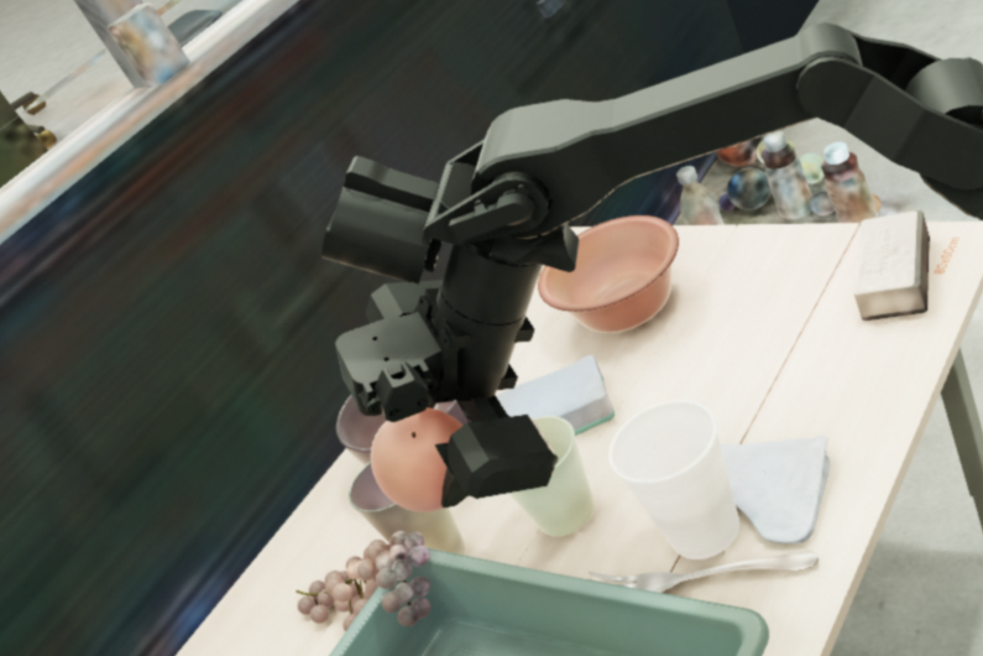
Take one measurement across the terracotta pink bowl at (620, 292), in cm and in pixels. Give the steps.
Real size ≈ 14.5 cm
Opposite edges: (572, 315), (671, 224)
Apparent size = √((671 − 572)² + (315 − 224)²) = 134 px
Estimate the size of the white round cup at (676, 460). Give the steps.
Real size ≈ 12.6 cm
Opposite edges: (639, 412), (735, 535)
Apparent size = √((735 − 639)² + (535 − 412)²) = 156 px
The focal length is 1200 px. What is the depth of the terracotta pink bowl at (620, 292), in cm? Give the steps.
Distance from the camera = focal length × real size ÷ apparent size = 1200 × 14.5 ÷ 134 = 129.9 cm
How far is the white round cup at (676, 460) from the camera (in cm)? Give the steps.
Distance from the camera = focal length × real size ÷ apparent size = 1200 × 12.6 ÷ 156 = 96.9 cm
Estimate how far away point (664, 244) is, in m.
1.276
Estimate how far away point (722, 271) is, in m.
1.290
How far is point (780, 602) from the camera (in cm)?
91.4
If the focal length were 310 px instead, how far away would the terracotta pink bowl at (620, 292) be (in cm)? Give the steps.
Distance from the camera = focal length × real size ÷ apparent size = 310 × 14.5 ÷ 134 = 33.5 cm
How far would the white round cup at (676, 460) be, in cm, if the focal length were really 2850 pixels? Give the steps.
Distance from the camera = focal length × real size ÷ apparent size = 2850 × 12.6 ÷ 156 = 230.2 cm
